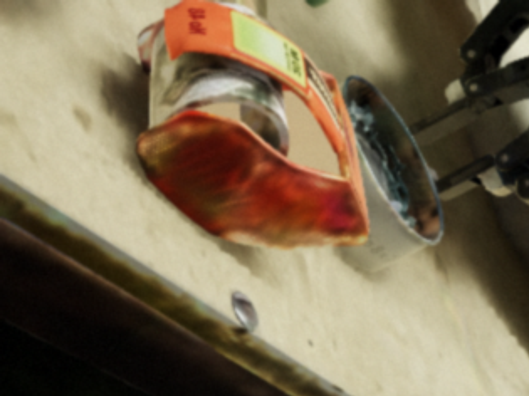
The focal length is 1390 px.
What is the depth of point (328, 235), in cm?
52.0
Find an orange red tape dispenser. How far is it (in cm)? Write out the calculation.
Location: (239, 158)
Opposite edges: (251, 10), (251, 244)
Apparent size = 244 - 10 = 234 px
Actual size ≈ 8.5 cm
Distance = focal length × actual size / apparent size = 1390 × 8.5 / 234 = 50.5 cm
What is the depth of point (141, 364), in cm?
50.2
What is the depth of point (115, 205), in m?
0.452
